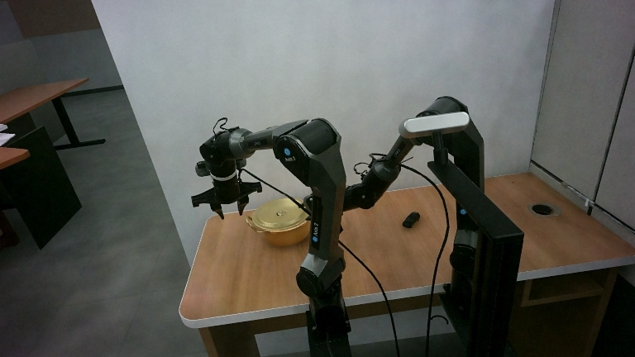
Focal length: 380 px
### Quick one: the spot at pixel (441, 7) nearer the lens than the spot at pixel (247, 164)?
Yes

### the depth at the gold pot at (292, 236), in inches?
The depth is 41.2 inches.

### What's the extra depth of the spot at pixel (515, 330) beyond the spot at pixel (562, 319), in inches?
Roughly 12.0 inches.

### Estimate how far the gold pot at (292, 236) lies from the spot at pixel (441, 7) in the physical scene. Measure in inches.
Somewhere around 29.3 inches.

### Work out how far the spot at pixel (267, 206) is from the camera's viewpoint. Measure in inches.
It's about 44.3 inches away.

